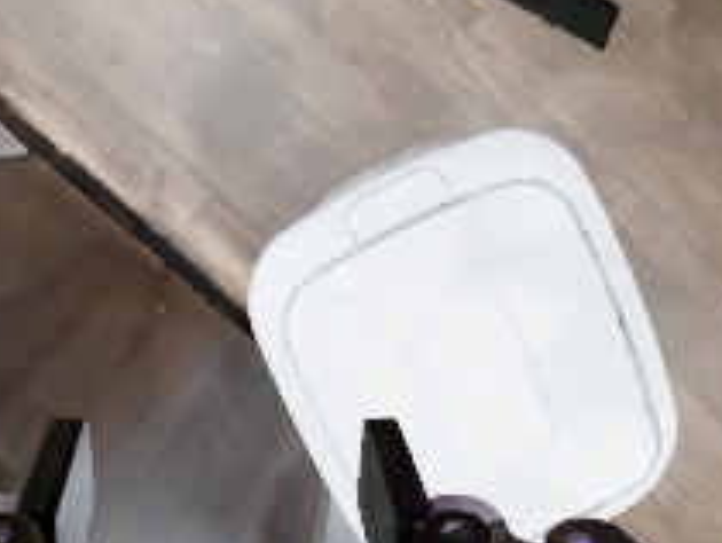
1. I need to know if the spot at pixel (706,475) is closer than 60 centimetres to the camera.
nope
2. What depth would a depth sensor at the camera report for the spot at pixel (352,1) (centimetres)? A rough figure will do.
Maybe 113 centimetres.
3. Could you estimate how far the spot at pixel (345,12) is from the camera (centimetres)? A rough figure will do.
The depth is 113 centimetres.
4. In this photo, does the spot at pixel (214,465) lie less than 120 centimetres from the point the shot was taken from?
yep
